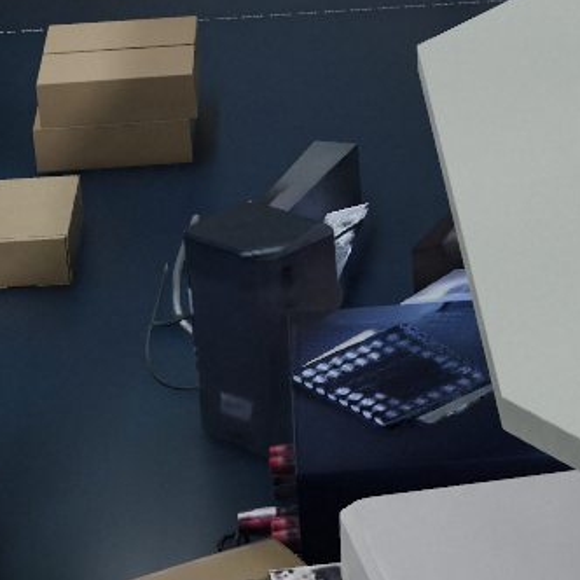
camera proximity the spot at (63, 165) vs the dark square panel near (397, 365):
The dark square panel near (397, 365).
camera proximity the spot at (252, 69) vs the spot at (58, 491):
The spot at (58, 491).
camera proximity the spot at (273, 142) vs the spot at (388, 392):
The spot at (388, 392).
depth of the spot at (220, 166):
3.40 m.
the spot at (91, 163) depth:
3.42 m.
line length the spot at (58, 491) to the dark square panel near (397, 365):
0.39 m.
